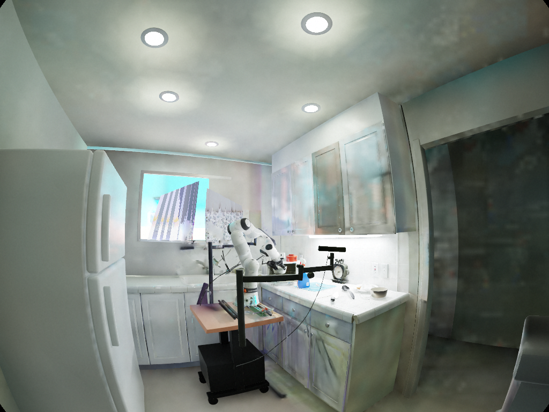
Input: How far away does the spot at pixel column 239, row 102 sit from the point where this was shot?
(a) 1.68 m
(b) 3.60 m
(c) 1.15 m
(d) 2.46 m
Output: a
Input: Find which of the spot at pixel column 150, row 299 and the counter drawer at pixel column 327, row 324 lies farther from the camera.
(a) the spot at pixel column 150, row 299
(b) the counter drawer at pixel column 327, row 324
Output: a
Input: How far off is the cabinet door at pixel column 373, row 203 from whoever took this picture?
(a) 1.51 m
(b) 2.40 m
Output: a
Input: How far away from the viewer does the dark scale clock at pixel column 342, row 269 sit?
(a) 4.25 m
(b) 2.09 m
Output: b
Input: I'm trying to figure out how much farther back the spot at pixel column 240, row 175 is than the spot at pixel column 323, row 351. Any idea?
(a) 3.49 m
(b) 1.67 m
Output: b
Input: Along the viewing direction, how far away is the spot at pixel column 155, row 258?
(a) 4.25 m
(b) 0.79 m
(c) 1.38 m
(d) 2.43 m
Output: d
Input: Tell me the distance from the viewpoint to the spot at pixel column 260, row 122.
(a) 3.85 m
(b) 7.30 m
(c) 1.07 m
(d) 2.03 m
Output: d
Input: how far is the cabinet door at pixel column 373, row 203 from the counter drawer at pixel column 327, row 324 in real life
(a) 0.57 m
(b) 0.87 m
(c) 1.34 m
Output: b
